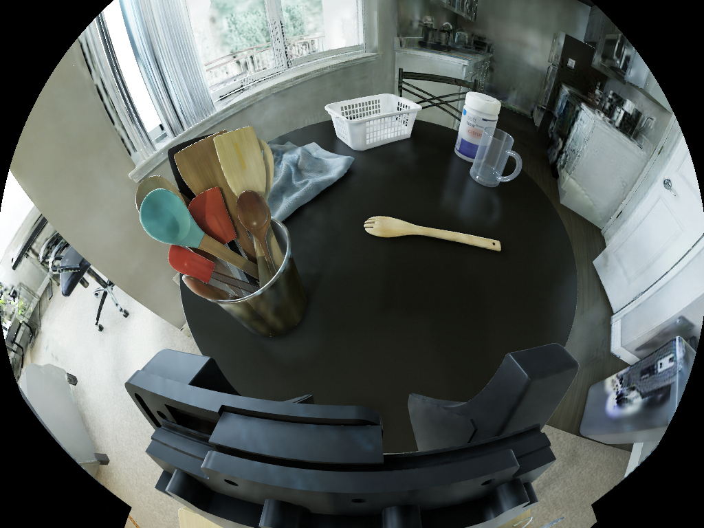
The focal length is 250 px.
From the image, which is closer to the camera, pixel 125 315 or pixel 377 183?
pixel 377 183

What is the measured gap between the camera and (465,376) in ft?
1.106

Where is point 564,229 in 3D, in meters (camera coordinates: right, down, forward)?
(0.594, -0.097, 0.501)

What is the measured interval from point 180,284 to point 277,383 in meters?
0.326

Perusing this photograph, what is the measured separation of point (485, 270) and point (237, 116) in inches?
43.83

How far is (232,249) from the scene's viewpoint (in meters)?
0.328

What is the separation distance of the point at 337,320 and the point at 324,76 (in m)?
1.435

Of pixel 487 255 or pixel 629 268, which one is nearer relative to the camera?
pixel 487 255

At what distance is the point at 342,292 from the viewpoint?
1.429 feet

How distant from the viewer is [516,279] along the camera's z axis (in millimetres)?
428

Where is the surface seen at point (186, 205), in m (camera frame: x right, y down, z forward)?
(-0.221, -0.079, 0.270)

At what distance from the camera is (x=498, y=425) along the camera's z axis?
0.046 metres

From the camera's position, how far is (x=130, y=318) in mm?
1208

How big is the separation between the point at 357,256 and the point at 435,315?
0.186 meters

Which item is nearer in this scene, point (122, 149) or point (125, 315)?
point (122, 149)

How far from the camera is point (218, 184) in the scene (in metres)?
0.293

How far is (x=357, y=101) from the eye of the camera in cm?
72.3
